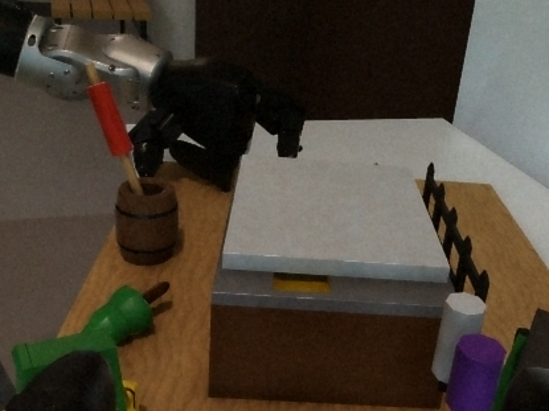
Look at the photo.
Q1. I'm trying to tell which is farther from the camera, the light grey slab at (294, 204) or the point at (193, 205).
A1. point at (193, 205)

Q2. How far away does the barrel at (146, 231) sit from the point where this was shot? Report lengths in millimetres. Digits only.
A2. 461

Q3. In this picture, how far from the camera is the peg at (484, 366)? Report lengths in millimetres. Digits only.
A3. 193

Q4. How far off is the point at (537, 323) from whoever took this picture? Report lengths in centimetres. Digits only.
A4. 21.2

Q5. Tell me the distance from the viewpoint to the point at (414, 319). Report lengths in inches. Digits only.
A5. 13.2

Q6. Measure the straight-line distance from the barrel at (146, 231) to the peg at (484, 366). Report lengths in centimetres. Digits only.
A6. 30.7

